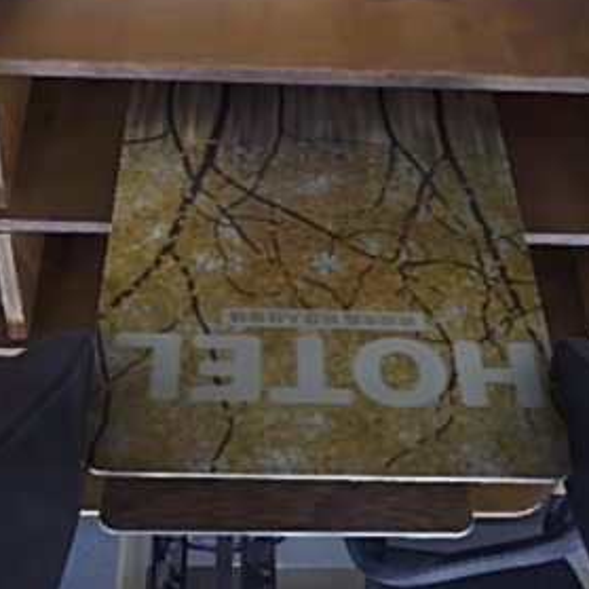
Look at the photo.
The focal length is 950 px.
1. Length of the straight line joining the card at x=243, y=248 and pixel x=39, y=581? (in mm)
49 mm
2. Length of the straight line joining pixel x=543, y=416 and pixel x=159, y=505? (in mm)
59 mm
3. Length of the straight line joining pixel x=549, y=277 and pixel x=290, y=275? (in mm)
70 mm
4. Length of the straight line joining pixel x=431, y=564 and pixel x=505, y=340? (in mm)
903 mm
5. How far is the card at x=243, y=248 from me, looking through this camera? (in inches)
4.8 in
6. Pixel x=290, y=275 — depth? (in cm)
11.9 cm
